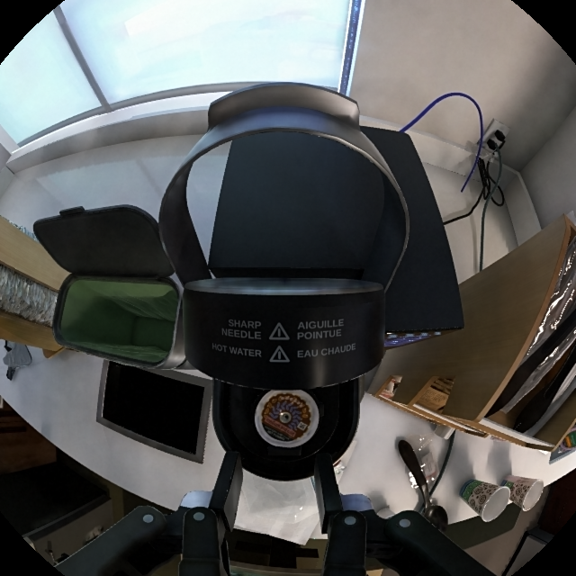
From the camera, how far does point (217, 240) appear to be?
18.5 cm

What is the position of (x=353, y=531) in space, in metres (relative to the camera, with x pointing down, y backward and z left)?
(0.079, -0.052, -0.021)

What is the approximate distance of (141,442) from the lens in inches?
16.08

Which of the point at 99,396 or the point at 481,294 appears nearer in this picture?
the point at 481,294

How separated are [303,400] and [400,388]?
215mm

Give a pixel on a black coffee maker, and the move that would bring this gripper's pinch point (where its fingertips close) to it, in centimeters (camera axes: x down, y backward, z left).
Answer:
(356, 243), offset (-12.1, -8.0, -5.8)

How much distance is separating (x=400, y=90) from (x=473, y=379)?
2.163ft

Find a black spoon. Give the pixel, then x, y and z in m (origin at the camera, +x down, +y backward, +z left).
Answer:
(405,448), at (0.322, -0.394, -0.236)

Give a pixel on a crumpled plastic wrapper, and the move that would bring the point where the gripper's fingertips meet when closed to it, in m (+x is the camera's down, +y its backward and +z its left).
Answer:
[423,455], offset (0.262, -0.283, -0.287)

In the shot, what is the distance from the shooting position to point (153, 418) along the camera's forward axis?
69.2cm

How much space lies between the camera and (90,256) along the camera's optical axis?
0.865 ft

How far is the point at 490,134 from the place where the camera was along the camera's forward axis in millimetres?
459

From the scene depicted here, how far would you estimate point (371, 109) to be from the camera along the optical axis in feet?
1.761

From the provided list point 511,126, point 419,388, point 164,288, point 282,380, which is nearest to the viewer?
point 282,380

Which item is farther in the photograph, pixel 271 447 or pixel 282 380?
pixel 271 447

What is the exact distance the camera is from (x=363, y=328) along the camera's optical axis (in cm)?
9.3

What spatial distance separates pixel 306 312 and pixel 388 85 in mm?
681

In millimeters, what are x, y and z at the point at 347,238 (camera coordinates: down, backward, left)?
(-37, -185, -46)

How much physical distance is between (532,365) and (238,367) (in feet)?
0.817

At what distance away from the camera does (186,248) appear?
0.135m
